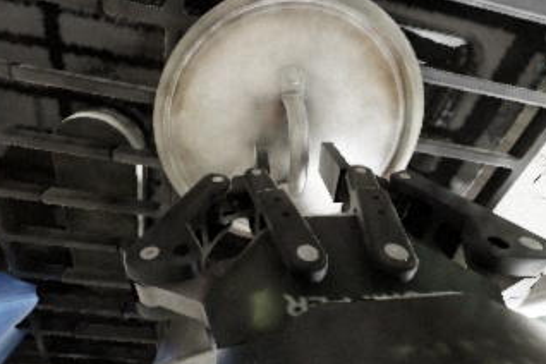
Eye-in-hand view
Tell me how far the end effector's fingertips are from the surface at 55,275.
0.274 m
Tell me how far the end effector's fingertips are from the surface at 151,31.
0.163 m
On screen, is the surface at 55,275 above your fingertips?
no
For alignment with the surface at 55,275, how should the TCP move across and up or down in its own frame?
0.227 m to the left, 0.149 m down
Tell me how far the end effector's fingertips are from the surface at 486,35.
0.187 m
